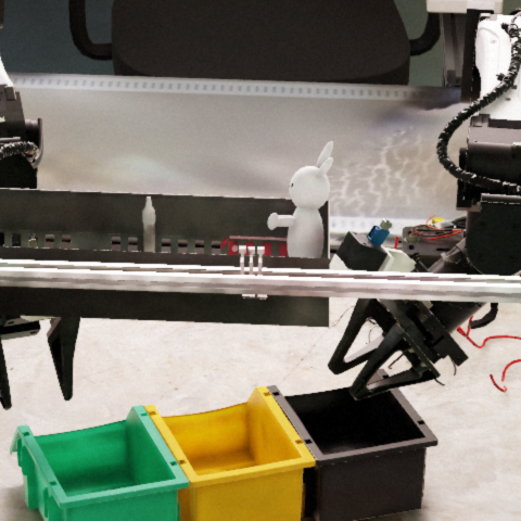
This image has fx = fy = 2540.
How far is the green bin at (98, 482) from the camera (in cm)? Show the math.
Actual size ≈ 15.3 cm
Opposite edges: (17, 462), (177, 462)
Size in the image = 177 - 17 = 160 px
Distance = focal length * actual size / size in the image = 2540 * 15.3 / 160 = 242.9 cm
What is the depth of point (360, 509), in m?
2.339
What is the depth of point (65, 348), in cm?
228.8
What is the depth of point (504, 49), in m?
2.367
